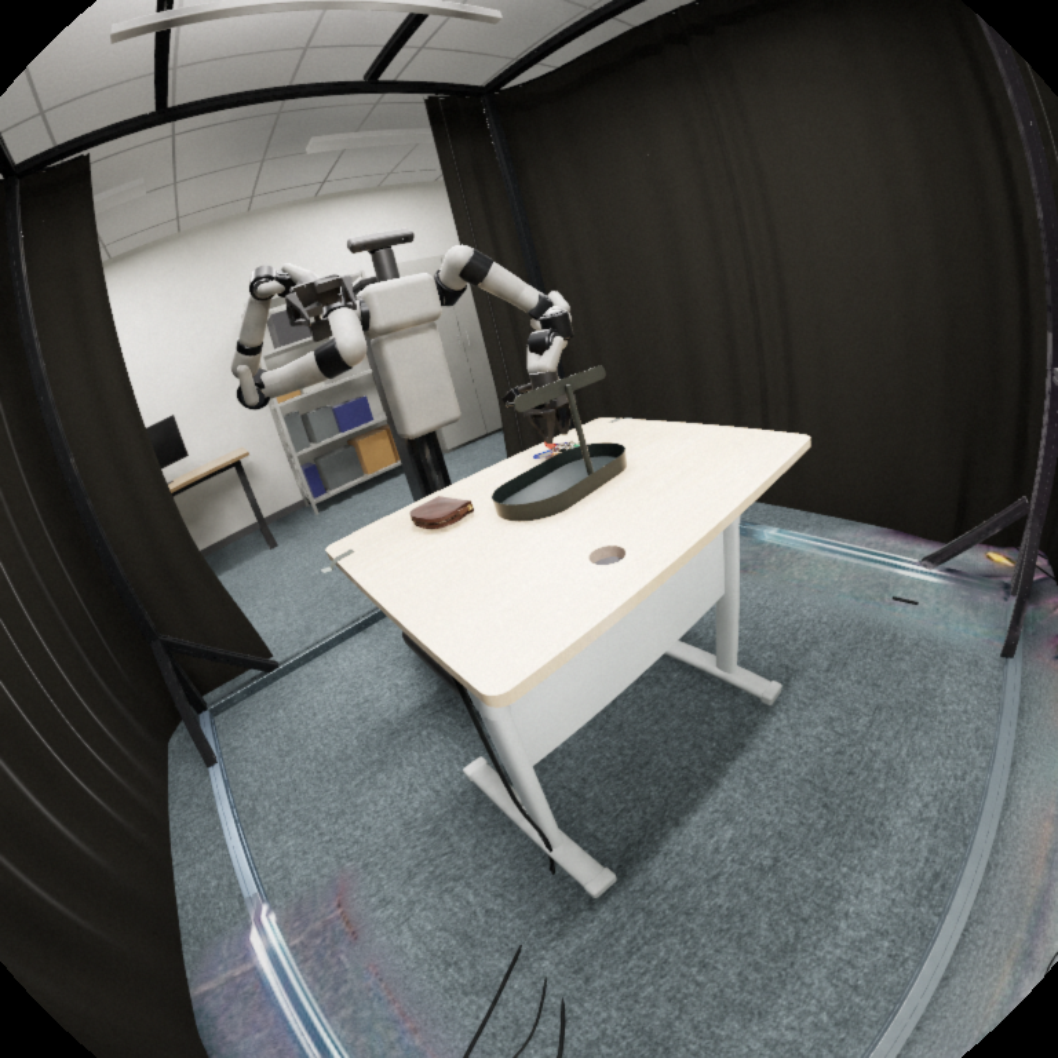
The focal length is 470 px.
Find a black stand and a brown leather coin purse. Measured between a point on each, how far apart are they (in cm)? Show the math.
Black stand: at (573, 469), depth ≈ 91.7 cm
Brown leather coin purse: at (423, 518), depth ≈ 79.6 cm
Gap across the image ≈ 28.7 cm
Depth gap = 91.7 - 79.6 = 12.1 cm
Straight-line distance = √(gap across the image² + depth gap²) = √(28.7² + 12.1²) = 31.1 cm
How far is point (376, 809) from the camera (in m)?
1.052
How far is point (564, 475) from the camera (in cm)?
89.4
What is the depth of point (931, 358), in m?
1.184
